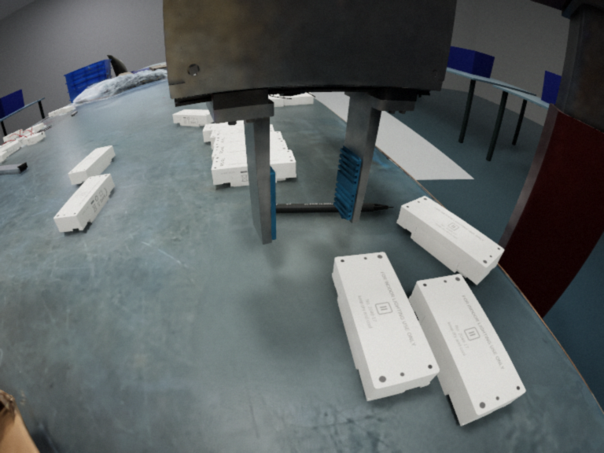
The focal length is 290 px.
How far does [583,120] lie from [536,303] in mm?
299

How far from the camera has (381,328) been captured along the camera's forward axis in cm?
14.7

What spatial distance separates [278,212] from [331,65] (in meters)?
0.17

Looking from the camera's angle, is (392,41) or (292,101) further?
(292,101)

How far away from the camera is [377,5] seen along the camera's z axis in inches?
3.84

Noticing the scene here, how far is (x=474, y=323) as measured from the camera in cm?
14.4

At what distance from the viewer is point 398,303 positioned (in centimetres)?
16.0

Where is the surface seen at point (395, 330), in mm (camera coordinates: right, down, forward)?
(52, 57, 145)

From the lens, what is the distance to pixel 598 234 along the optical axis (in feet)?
0.81

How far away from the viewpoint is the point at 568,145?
0.24m

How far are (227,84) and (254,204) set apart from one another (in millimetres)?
79

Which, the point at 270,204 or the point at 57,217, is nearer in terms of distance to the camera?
the point at 270,204

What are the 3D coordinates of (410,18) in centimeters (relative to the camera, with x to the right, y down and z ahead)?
(5.2, -10.0, 10.6)

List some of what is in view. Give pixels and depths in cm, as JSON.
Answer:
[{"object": "white component", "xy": [448, 248], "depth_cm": 21.0}]

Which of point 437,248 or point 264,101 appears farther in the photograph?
point 437,248

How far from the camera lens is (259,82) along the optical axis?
0.339 feet

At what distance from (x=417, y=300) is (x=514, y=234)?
0.31 meters

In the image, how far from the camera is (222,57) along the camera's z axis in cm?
9.1
